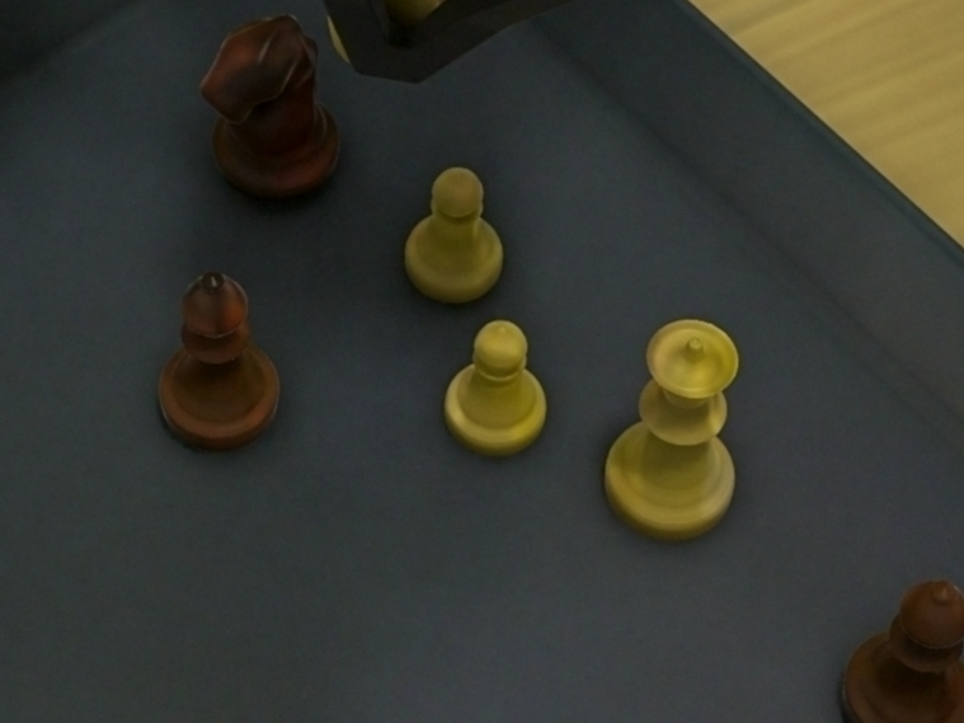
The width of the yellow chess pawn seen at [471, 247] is 2.0cm.
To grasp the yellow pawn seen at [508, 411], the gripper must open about 2.0cm.
